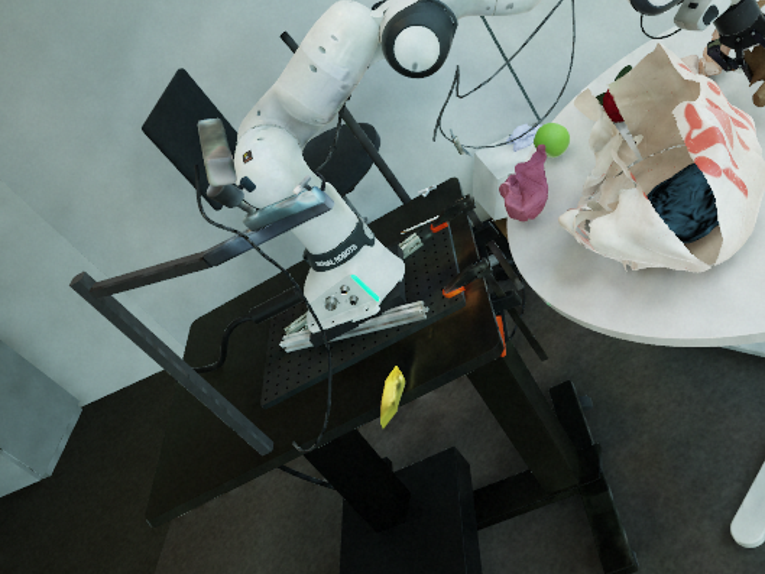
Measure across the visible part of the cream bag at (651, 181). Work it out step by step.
Physical size ≈ 32.7 cm
Edge pixels: (600, 254), (720, 86)
Size in pixels = √((720 − 600)² + (254 − 86)²) = 206 px
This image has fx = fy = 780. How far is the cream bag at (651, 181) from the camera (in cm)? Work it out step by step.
Depth = focal length × physical size / size in pixels = 780 × 32.7 / 206 = 123.8 cm
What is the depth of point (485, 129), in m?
2.81
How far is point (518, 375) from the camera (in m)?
1.70
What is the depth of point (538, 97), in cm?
273.3
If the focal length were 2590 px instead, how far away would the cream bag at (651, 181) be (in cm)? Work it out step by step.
Depth = focal length × physical size / size in pixels = 2590 × 32.7 / 206 = 411.1 cm
